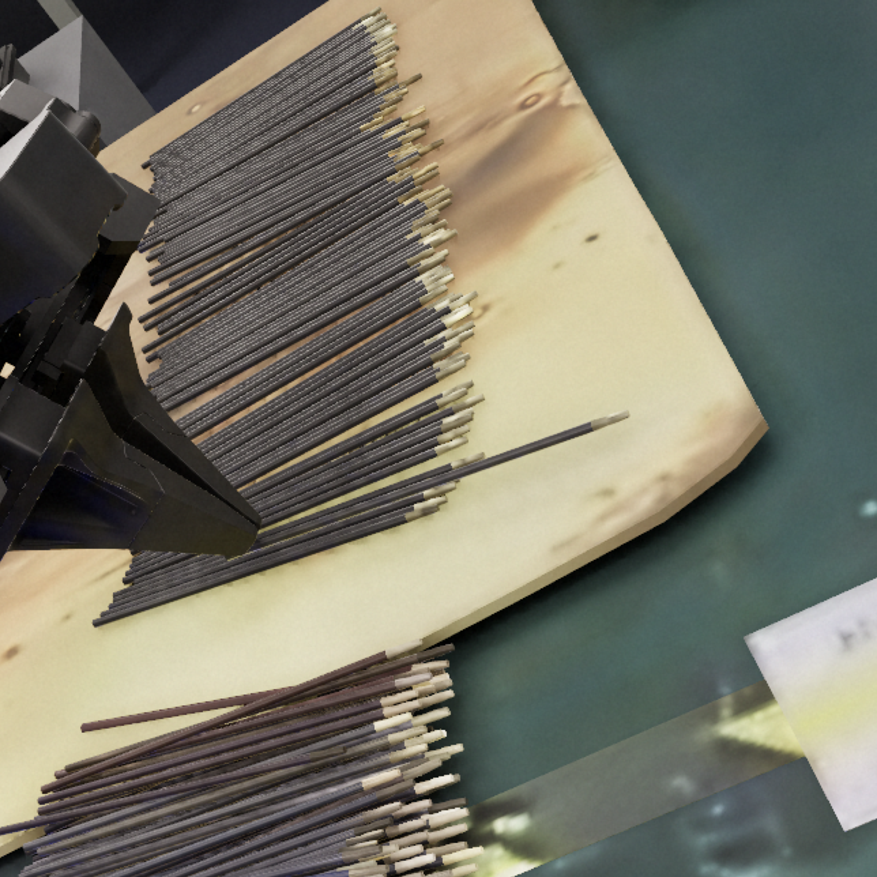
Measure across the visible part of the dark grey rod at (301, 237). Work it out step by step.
Actual size ≈ 13.2 cm
Edges: (144, 329), (419, 169)
Size in pixels = sqrt((419 - 144)^2 + (329 - 169)^2) = 318 px
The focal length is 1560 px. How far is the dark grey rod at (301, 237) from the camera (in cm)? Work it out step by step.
Distance from the camera = focal length * actual size / size in pixels = 1560 * 13.2 / 318 = 64.8 cm
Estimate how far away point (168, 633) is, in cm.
50.8
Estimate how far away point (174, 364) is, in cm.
62.2
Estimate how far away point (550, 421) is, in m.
0.469
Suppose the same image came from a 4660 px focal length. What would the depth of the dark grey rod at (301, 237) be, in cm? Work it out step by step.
Distance from the camera = focal length * actual size / size in pixels = 4660 * 13.2 / 318 = 193.4 cm
